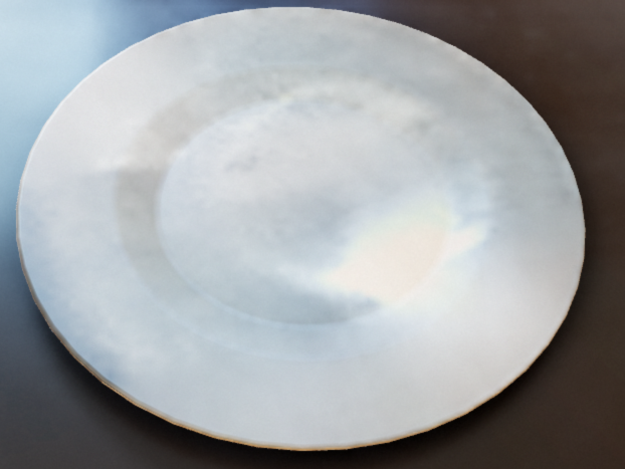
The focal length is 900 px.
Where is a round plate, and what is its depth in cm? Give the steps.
Pixel: (447, 233)
Opposite edges: (16, 228), (584, 228)
Span in pixels = 584 - 16 = 568 px
Actual span ≈ 16.6 cm
Depth = focal length * actual span / span in pixels = 900 * 16.6 / 568 = 26.3 cm
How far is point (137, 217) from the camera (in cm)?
26.8
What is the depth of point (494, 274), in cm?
26.0
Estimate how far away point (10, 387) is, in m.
0.240
